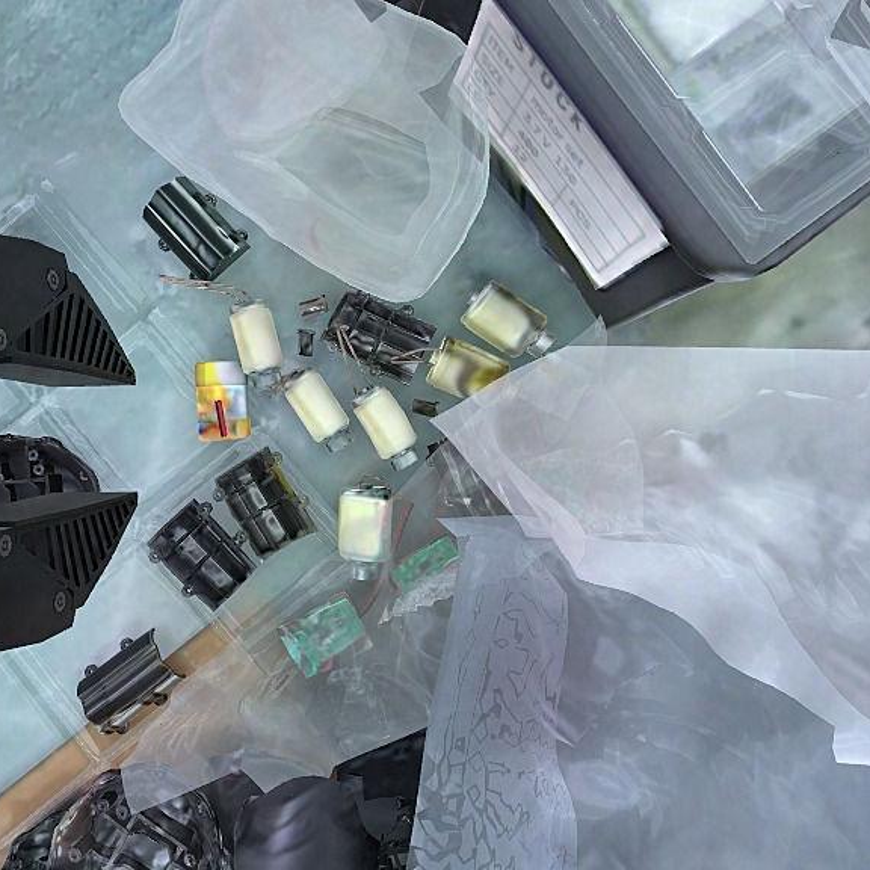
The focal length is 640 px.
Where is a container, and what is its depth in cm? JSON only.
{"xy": [698, 73], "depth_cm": 14.3}
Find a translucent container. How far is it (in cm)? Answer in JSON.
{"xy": [299, 107], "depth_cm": 23.2}
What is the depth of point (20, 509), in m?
0.162
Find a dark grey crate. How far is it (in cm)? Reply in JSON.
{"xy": [663, 243], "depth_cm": 16.7}
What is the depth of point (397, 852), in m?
0.224
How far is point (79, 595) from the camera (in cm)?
16.4
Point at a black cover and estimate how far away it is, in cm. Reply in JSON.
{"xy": [138, 684], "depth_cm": 25.3}
